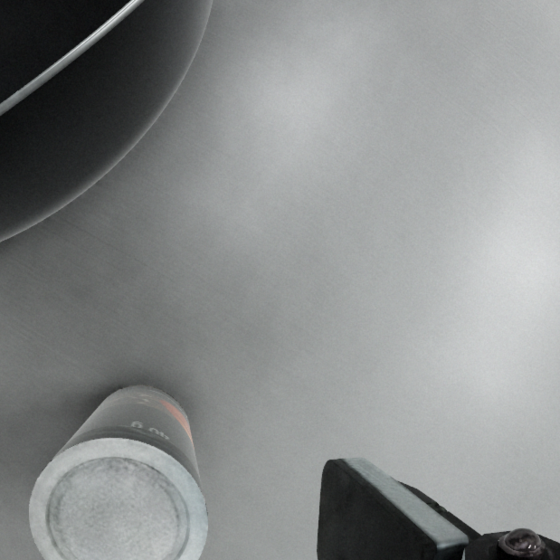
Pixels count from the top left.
Does the small spice jar at (173,424) lie farther from the camera than the spot at (164,318)? no
What's the camera's distance to the spot at (46,113)? [metres] ~0.087 meters
Report the point-to-point distance between the small spice jar at (173,424) and the spot at (109,275). [metres] ~0.078 meters
The spot at (338,520) — depth? [metres] ~0.067 meters
